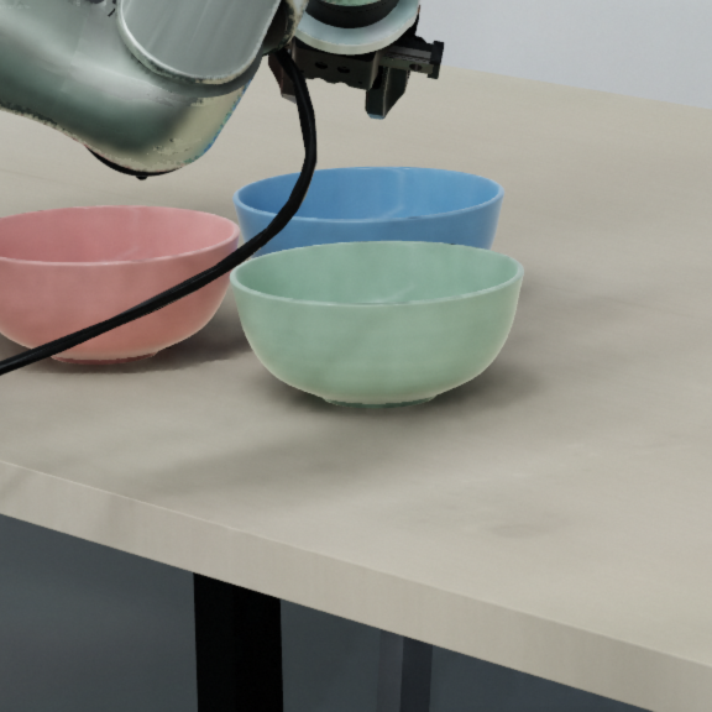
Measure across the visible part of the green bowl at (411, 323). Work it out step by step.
True span ≈ 12.1 cm
Opposite edges: (241, 325), (511, 325)
Apparent span = 511 - 241 = 270 px
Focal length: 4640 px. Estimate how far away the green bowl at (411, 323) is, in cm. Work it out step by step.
Depth = focal length * true span / apparent span = 4640 * 12.1 / 270 = 207.9 cm
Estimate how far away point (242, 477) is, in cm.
197.3
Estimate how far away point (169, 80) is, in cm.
181.7
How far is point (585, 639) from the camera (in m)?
1.75
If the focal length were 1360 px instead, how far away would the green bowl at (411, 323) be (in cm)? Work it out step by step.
Depth = focal length * true span / apparent span = 1360 * 12.1 / 270 = 60.9 cm
